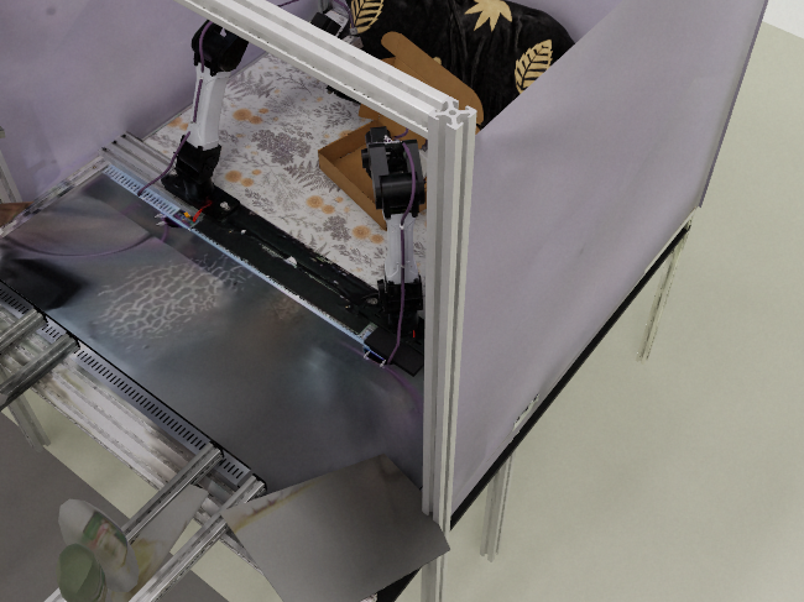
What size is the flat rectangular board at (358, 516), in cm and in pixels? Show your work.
True size ≈ 31.3 cm
Edge pixels: (262, 572), (414, 485)
Size in pixels = √((414 - 262)² + (572 - 485)²) = 175 px
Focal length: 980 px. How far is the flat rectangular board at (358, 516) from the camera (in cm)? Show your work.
Depth = focal length × true size / size in pixels = 980 × 31.3 / 175 = 175.3 cm
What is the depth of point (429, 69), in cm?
226.1
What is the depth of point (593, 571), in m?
2.561
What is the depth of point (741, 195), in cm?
348.3
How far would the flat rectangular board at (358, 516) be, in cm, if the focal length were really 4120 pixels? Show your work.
Depth = focal length × true size / size in pixels = 4120 × 31.3 / 175 = 736.9 cm
